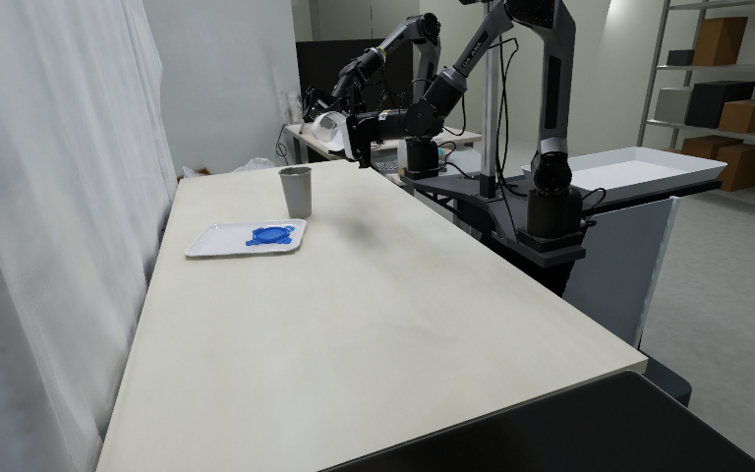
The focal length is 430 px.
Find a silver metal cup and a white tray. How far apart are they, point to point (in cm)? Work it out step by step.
Silver metal cup: at (296, 206), depth ≈ 112.2 cm
White tray: at (232, 243), depth ≈ 100.6 cm
Gap in the image plane ≈ 15.9 cm
Depth gap = 112.2 − 100.6 = 11.6 cm
Total distance = √(gap in the image plane² + depth gap²) = √(15.9² + 11.6²) = 19.7 cm
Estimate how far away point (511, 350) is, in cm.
61.0
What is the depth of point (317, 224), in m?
1.099
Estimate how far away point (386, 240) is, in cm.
98.7
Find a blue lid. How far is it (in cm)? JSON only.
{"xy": [276, 231], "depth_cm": 104.8}
